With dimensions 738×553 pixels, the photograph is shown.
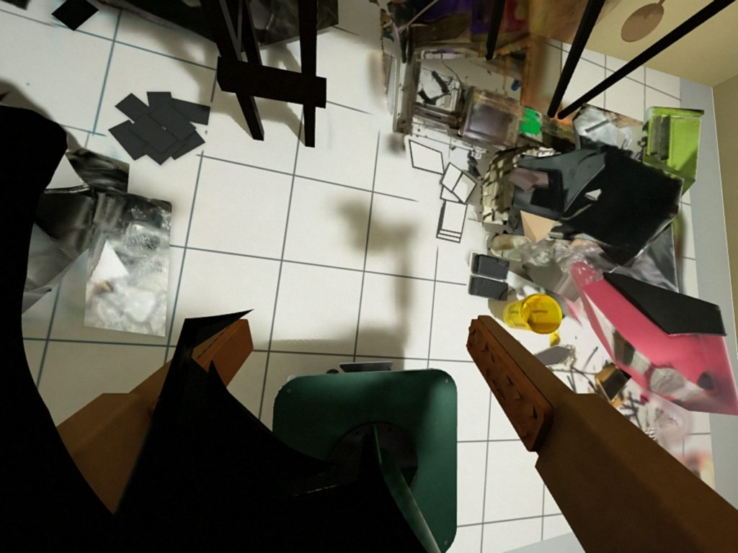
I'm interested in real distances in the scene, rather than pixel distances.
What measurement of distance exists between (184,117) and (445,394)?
1.197 meters

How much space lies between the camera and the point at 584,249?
800 millimetres

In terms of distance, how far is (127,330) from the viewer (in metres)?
0.669

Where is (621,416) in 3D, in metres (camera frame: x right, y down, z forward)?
(0.042, 0.023, 0.040)

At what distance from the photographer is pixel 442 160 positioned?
100.2 centimetres

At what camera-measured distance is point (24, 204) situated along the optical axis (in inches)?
0.41

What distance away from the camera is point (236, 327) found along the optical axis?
73 millimetres

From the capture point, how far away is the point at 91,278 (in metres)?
0.636

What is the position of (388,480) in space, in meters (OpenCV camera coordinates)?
(0.042, 0.434, 0.509)

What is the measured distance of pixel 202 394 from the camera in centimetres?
1.5

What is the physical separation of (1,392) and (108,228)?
0.976 meters

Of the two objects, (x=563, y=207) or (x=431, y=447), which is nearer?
(x=431, y=447)

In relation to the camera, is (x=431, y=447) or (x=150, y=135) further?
(x=150, y=135)

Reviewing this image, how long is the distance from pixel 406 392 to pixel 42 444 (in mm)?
726

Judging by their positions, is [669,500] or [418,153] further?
[418,153]

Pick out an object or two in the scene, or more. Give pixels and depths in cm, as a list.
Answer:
- white panel (454, 215): 99.3 cm
- black panel (158, 157): 76.0 cm
- mauve brown angular block (529, 179): 81.4 cm

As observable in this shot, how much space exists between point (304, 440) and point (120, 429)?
67.5 cm

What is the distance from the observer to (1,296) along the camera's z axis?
10 millimetres
